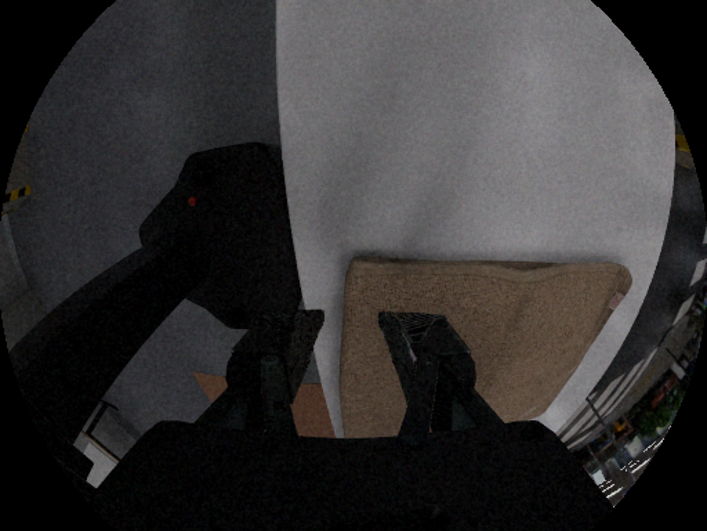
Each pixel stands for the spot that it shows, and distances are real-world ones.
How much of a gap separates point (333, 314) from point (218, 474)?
18.5cm

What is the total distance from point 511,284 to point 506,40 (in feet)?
0.68

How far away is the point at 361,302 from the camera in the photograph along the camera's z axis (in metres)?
0.19

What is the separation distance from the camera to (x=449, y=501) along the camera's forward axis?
21 mm

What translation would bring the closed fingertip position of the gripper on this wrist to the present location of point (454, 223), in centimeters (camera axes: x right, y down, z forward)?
(7.9, -6.4, 0.9)

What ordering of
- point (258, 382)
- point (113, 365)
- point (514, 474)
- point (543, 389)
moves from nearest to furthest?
1. point (514, 474)
2. point (258, 382)
3. point (543, 389)
4. point (113, 365)

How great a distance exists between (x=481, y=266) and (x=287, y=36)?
22.9 centimetres

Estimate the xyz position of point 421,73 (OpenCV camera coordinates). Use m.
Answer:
(0.047, -0.132, 0.129)

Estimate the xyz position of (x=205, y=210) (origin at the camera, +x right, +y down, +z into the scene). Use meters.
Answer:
(-0.438, -0.161, 0.621)

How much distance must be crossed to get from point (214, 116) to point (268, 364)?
1.08 metres

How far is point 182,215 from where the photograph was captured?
622mm

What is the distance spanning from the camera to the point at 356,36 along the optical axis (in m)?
0.12

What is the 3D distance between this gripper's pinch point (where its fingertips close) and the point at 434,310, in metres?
0.08

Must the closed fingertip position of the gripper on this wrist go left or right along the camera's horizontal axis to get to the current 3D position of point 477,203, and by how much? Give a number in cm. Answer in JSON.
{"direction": "right", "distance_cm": 9.7}

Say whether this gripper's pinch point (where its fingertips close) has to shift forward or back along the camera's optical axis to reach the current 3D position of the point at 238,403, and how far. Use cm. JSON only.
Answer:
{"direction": "back", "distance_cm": 10.2}

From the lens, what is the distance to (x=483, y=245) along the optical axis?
0.598 ft

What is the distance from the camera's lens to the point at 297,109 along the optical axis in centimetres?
14.0

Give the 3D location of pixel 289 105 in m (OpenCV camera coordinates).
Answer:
(-0.044, -0.109, 0.139)

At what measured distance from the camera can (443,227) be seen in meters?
0.18

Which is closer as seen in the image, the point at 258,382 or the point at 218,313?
the point at 258,382

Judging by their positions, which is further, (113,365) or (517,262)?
(113,365)

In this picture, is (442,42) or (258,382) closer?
(258,382)

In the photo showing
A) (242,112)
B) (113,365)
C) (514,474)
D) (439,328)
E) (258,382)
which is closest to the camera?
(514,474)

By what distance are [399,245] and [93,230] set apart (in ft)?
6.12

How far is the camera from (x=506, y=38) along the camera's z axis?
10.6 cm

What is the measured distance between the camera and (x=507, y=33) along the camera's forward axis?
104 mm

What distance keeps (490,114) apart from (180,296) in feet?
2.35
